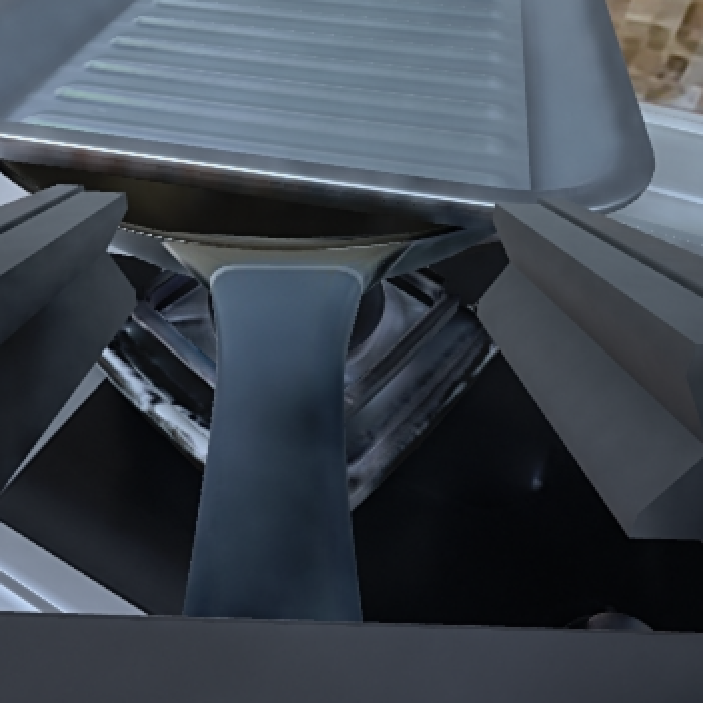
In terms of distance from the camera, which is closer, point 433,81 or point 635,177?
point 635,177

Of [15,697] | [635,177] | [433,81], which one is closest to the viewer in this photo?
[15,697]

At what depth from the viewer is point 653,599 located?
0.302m

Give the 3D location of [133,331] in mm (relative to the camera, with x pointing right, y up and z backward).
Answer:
(-152, 14, -378)

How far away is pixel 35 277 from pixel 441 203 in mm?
133

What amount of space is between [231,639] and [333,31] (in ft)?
1.154

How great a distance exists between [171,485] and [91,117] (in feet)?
0.644

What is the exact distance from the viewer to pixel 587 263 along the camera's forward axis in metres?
0.069

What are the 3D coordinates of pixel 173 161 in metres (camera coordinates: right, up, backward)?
(-0.058, 0.062, -0.176)

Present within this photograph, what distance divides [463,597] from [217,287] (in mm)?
204

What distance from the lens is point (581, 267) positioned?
69 millimetres

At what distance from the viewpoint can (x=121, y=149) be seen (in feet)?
0.581

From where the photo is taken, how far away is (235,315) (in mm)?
176

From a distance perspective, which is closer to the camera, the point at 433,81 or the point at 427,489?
the point at 433,81

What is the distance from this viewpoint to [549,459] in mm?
346

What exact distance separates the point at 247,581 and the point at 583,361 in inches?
2.84

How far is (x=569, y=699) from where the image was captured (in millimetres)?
20

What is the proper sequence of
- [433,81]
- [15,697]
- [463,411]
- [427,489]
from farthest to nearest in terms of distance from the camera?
[463,411], [427,489], [433,81], [15,697]

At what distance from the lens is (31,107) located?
0.804 ft

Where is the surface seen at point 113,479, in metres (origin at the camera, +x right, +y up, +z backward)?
(-0.136, -0.072, -0.312)

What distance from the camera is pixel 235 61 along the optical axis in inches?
11.18

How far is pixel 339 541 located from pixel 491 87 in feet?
0.802

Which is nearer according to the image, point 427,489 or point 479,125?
point 479,125
